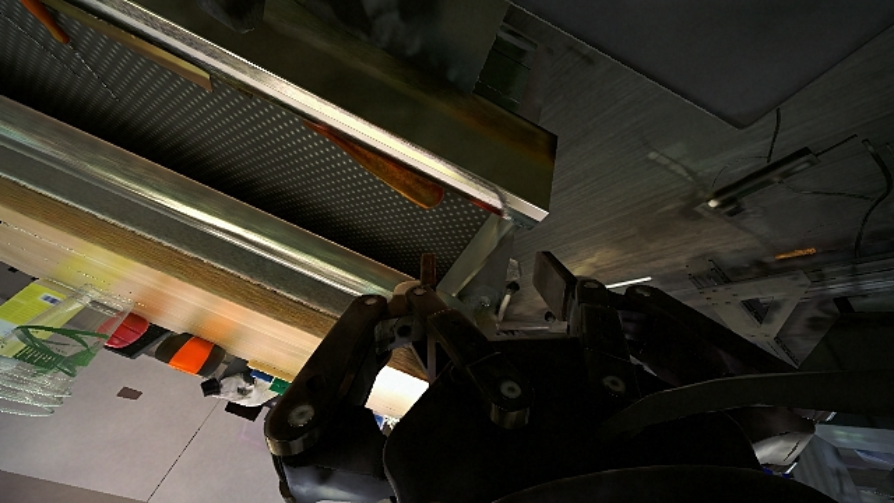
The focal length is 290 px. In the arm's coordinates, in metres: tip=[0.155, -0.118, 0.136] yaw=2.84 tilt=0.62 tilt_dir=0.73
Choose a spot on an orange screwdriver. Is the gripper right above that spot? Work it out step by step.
Orange screwdriver: at (41, 11)
Where the gripper would land: (504, 188)
Gap right in the image ≈ -0.343 m
Gap up in the image ≈ 0.064 m
Image right, in the arm's axes = (cos(yaw), sin(yaw)) = (cos(2.84), sin(2.84)) = (-0.955, 0.297)
Image up, in the arm's axes = (-sin(yaw), cos(yaw)) = (-0.297, -0.955)
Move = gap right · image right + gap up · image up = -0.343 · (-0.955, 0.297) + 0.064 · (-0.297, -0.955) = (0.309, -0.163) m
Target = tip + move = (0.155, -0.118) + (0.309, -0.163) = (0.464, -0.281) m
Length of the move = √(0.309² + (-0.163)²) = 0.349 m
Lined up (within 0.02 m)? 0.349 ≥ 0.02, so no
